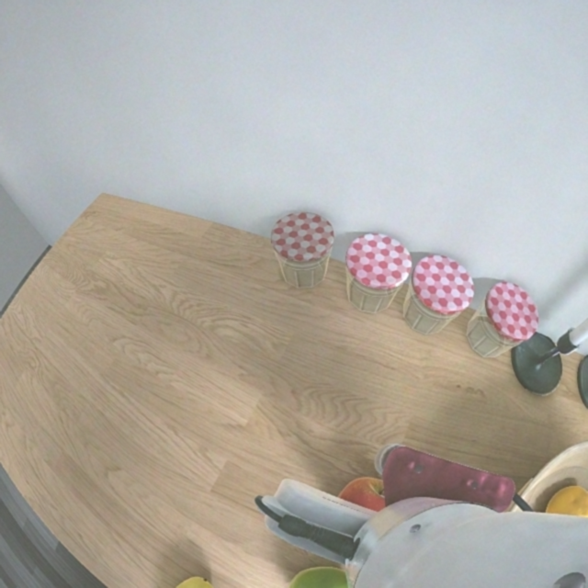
sensor-to-black candle holder at pixel (x=539, y=352) distance - 0.374 m
depth to pixel (x=493, y=299) - 0.337 m
pixel (x=300, y=493) depth - 0.157 m
